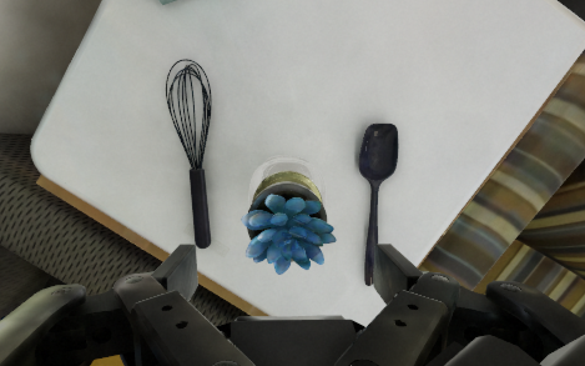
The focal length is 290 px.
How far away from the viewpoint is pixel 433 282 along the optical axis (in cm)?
9.3

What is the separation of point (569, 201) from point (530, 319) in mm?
636

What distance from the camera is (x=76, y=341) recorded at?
84mm

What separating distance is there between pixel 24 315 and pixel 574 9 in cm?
93.8

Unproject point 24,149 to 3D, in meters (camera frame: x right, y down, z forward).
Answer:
(-0.562, -0.069, 0.587)

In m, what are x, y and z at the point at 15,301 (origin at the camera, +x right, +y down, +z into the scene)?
(-0.596, 0.256, 0.594)

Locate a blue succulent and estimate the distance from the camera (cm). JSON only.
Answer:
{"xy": [282, 227], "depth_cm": 20.3}

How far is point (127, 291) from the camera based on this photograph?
0.084 meters

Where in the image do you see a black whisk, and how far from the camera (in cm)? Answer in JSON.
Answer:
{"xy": [201, 220], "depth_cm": 41.6}

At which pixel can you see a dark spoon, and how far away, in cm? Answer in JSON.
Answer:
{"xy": [376, 151], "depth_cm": 43.0}

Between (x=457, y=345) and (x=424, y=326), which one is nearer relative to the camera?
(x=457, y=345)

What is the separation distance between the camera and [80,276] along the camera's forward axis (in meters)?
0.501

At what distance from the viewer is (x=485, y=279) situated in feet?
2.375

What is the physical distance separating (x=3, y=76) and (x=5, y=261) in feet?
1.170

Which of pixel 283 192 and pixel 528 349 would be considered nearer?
pixel 528 349

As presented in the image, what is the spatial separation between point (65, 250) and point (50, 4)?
1.563 feet

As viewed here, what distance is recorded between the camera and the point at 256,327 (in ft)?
0.236

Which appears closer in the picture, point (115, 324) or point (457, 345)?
point (457, 345)

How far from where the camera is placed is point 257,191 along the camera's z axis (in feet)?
0.869

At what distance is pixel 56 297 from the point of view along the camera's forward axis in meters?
0.080
